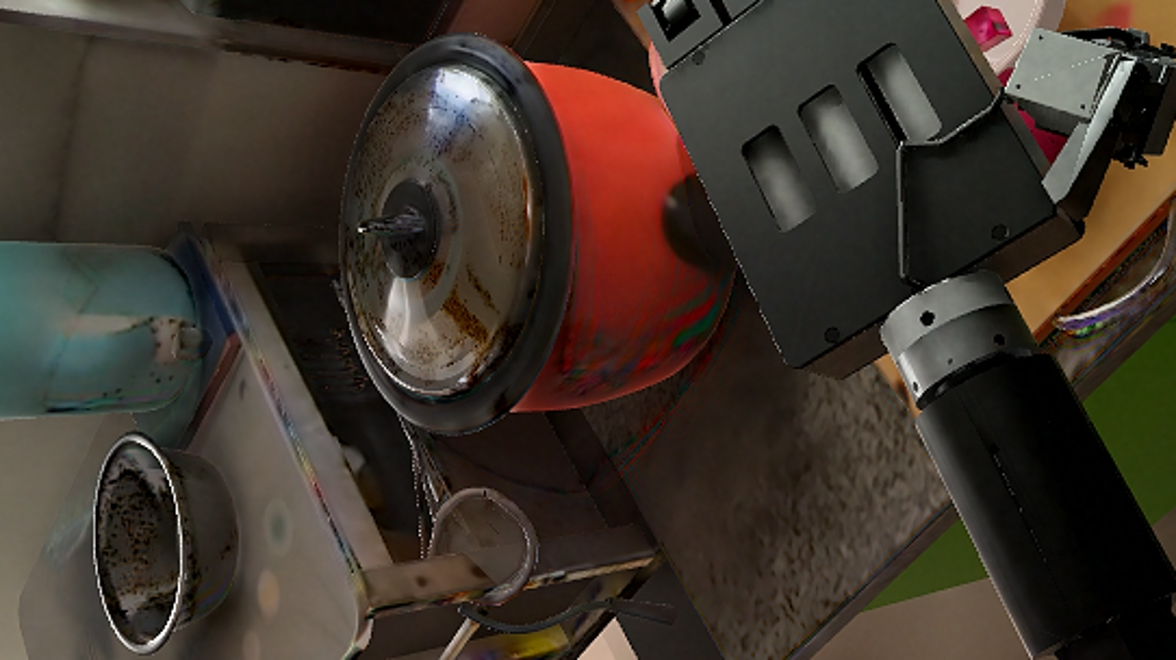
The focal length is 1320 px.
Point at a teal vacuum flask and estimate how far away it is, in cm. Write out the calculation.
Pixel: (133, 344)
Edges: (83, 243), (83, 414)
Apparent size = 414 - 243 = 171 px
True size ~ 13.3 cm
Depth = focal length * true size / apparent size = 1320 * 13.3 / 171 = 102.7 cm
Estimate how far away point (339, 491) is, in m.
0.959
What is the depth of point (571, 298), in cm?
87.6
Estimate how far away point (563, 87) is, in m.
0.923
